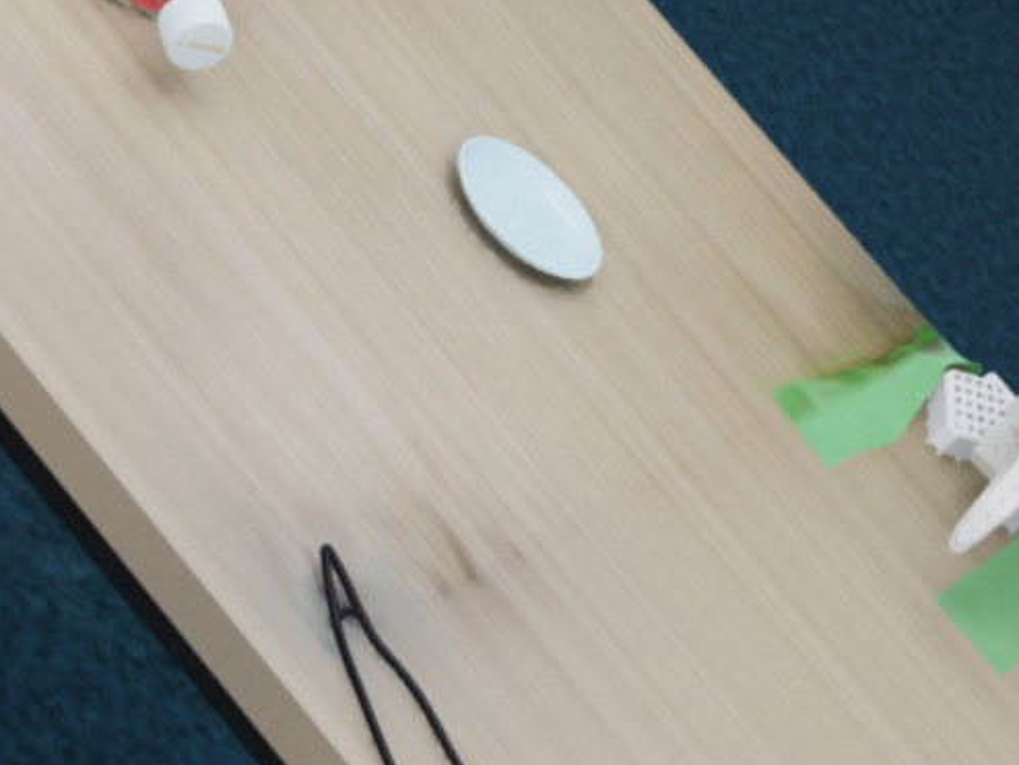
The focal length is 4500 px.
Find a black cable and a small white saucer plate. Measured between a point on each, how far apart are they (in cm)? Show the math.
Black cable: pixel (386, 654), depth ≈ 187.5 cm
Small white saucer plate: pixel (547, 229), depth ≈ 220.9 cm
Gap in the image plane ≈ 21.0 cm
Depth gap = 220.9 - 187.5 = 33.4 cm
Straight-line distance = √(gap in the image plane² + depth gap²) = √(21.0² + 33.4²) = 39.5 cm
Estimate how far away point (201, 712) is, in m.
3.03
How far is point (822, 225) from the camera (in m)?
2.42
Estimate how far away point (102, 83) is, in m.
2.05
